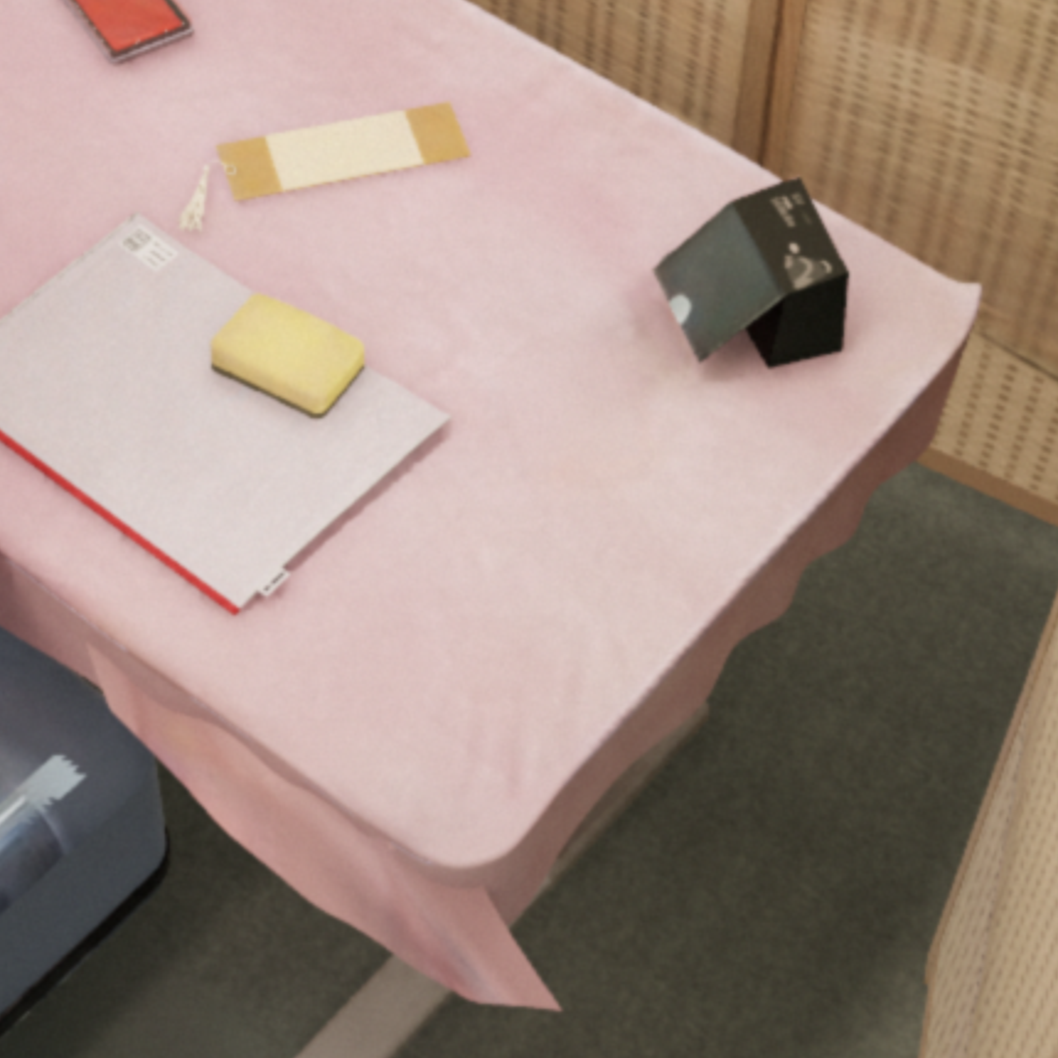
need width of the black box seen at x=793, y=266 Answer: ~0.14 m
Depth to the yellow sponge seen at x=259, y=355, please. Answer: ~1.99 m
